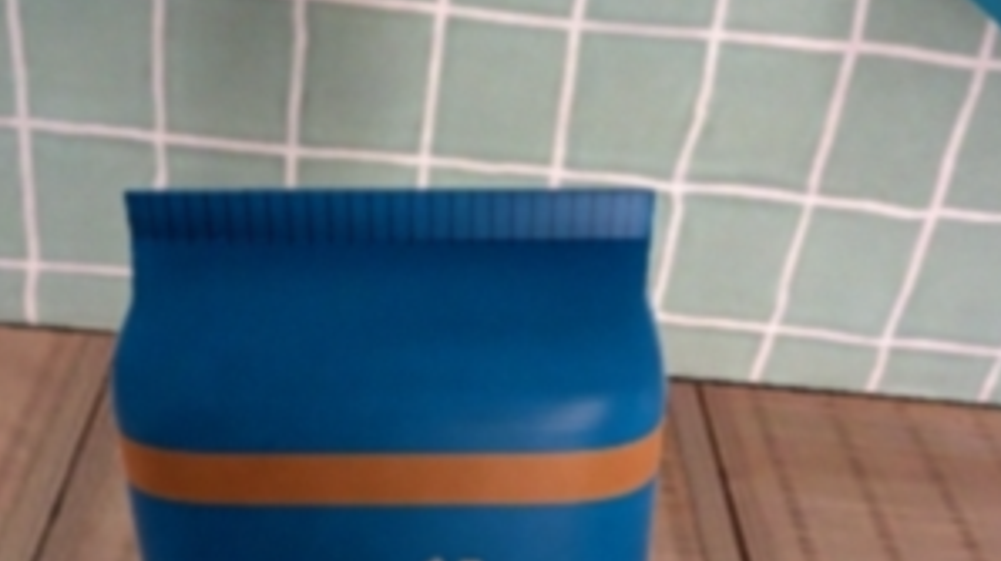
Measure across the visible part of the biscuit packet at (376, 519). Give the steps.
Physical span: about 5.0 cm
Edge pixels: (131, 519), (651, 519)
Span in the image = 651 - 131 = 520 px
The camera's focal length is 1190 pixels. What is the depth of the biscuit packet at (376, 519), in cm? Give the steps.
Depth = focal length * physical span / span in the image = 1190 * 5.0 / 520 = 11.4 cm
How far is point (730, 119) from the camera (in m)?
0.348
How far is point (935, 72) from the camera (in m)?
0.341
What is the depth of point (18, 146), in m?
0.347
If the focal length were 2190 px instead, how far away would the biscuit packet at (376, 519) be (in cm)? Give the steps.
Depth = focal length * physical span / span in the image = 2190 * 5.0 / 520 = 21.1 cm
